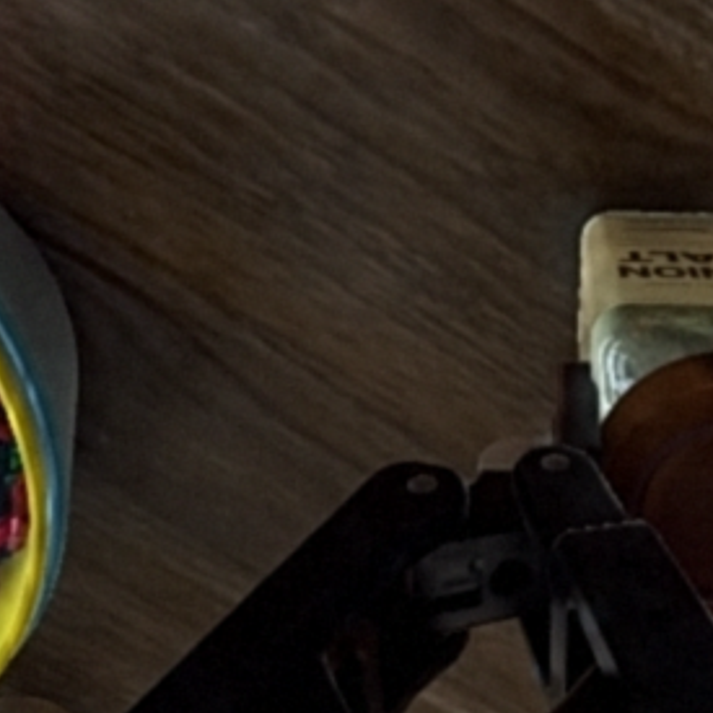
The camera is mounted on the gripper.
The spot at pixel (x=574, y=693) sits 3.4 inches from the camera.
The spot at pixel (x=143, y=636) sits 12.5 inches from the camera.
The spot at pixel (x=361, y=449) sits 10.7 inches from the camera.
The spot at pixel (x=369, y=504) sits 4.6 inches from the camera.
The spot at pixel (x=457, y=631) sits 4.9 inches from the camera.
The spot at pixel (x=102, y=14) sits 9.2 inches from the camera.
